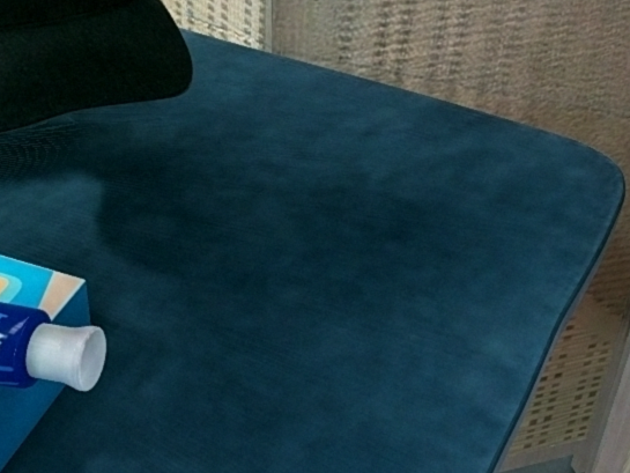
Q1. What distance separates the point at (163, 374) from the camera?
A: 51.0 cm
B: 24.7 cm
A1. A

Q2. Does the gap between the lens and the point at (10, 34) exceed 100 cm?
A: No
B: Yes
A2. A

Q3. Which one is deeper in the image, the point at (198, 75) or the point at (84, 97)?
A: the point at (84, 97)
B: the point at (198, 75)
A3. B

Q4. Compute the norm of the vector from the point at (198, 75) to the point at (68, 429).
A: 38.6 cm
B: 19.2 cm
A4. A

Q5. depth from camera for the point at (23, 446)
A: 21.8 cm
B: 46.7 cm
A5. B

